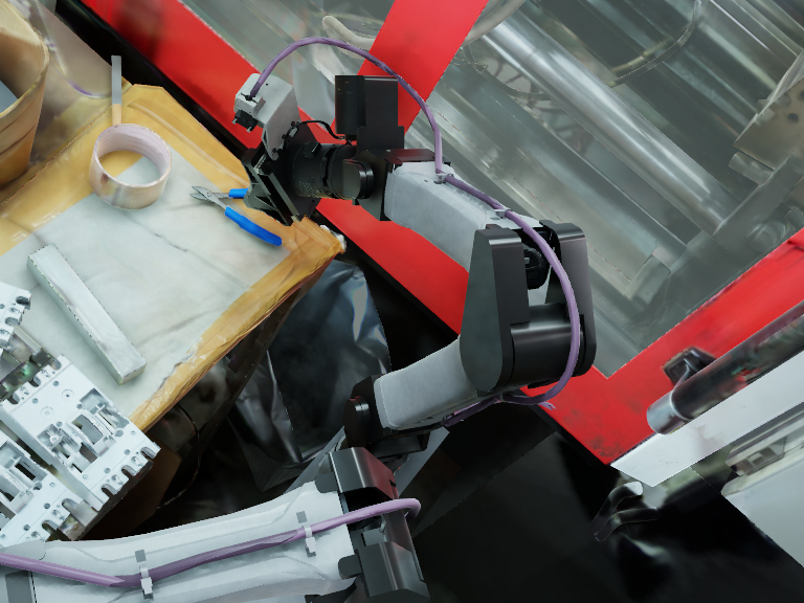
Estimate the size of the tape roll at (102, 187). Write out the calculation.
True size ≈ 10.0 cm
Edge pixels: (115, 207), (143, 125)
Size in pixels = sqrt((143 - 115)^2 + (207 - 125)^2) = 87 px
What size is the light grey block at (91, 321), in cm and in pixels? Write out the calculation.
True size ≈ 17.5 cm
Edge pixels: (36, 250), (135, 377)
Size in pixels = sqrt((135 - 36)^2 + (377 - 250)^2) = 161 px
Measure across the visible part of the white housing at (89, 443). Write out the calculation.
True size ≈ 13.0 cm
Edge pixels: (26, 382), (128, 480)
Size in pixels = sqrt((128 - 26)^2 + (480 - 382)^2) = 141 px
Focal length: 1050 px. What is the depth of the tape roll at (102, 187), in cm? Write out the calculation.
Depth = focal length * true size / size in pixels = 1050 * 10.0 / 87 = 120.7 cm
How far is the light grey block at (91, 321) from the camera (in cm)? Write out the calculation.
Depth = focal length * true size / size in pixels = 1050 * 17.5 / 161 = 114.1 cm
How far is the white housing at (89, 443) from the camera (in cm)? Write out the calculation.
Depth = focal length * true size / size in pixels = 1050 * 13.0 / 141 = 96.8 cm
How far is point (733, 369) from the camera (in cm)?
97.6
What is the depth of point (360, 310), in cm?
185.5
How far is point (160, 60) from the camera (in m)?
1.331
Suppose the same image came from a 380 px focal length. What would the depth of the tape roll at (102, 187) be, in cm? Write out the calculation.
Depth = focal length * true size / size in pixels = 380 * 10.0 / 87 = 43.7 cm
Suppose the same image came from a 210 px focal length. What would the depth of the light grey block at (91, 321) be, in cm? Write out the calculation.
Depth = focal length * true size / size in pixels = 210 * 17.5 / 161 = 22.8 cm
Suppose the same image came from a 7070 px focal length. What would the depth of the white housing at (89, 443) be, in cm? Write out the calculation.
Depth = focal length * true size / size in pixels = 7070 * 13.0 / 141 = 651.8 cm
